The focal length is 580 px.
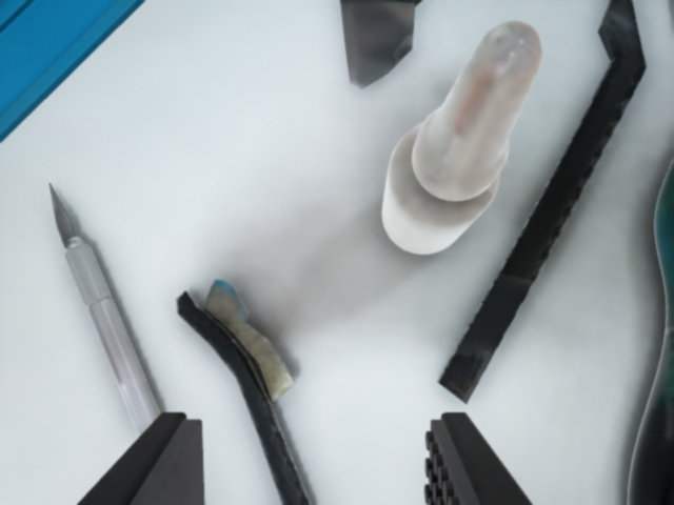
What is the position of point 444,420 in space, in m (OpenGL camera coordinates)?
(0.018, -0.029, -0.099)

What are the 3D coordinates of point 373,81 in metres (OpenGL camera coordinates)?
(0.012, 0.056, -0.190)

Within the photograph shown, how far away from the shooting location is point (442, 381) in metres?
0.173

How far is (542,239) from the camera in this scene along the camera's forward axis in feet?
0.582

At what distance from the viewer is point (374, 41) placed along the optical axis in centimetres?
19.2

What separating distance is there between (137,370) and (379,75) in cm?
12.1

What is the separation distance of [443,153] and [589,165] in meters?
0.092

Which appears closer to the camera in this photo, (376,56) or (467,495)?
(467,495)

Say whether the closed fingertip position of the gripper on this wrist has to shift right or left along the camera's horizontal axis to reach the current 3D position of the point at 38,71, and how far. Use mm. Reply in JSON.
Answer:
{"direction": "left", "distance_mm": 98}

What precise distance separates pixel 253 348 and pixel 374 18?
115mm

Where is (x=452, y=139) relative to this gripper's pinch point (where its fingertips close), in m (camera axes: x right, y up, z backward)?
(0.024, 0.058, 0.000)

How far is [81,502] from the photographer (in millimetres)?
73

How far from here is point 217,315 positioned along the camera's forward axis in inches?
6.98

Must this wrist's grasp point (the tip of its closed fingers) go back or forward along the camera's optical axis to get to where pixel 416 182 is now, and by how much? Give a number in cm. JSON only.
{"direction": "forward", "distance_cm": 2.8}

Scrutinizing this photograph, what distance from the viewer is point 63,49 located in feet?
0.652

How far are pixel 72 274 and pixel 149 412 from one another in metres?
0.050

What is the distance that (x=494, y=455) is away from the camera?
3.35 inches

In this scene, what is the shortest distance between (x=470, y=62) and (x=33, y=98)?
0.165 meters

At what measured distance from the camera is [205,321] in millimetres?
176

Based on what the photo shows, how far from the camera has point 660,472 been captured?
0.155 m

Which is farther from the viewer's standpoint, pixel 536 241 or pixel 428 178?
pixel 536 241

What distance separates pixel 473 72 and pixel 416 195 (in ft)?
0.159

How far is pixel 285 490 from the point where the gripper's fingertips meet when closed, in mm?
74

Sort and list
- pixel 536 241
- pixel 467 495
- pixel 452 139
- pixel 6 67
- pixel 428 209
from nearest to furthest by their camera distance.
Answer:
1. pixel 467 495
2. pixel 452 139
3. pixel 428 209
4. pixel 536 241
5. pixel 6 67

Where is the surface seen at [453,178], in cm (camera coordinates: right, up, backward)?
(2.3, 1.5, -11.4)

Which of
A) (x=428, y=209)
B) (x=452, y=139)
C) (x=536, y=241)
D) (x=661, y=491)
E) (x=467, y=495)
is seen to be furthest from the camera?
(x=536, y=241)

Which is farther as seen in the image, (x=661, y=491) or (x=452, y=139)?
(x=661, y=491)
